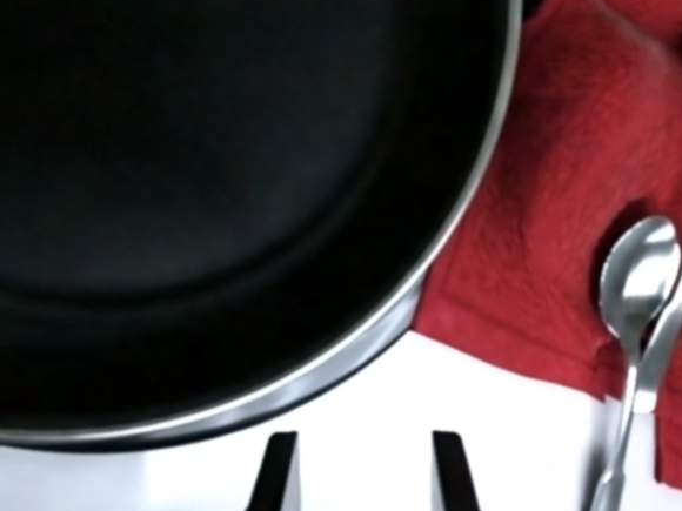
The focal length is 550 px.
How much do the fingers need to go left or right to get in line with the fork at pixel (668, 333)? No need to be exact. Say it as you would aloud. Right by eleven centimetres.
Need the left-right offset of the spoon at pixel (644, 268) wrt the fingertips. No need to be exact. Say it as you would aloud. Right by ten centimetres.
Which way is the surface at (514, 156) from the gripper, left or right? Right.
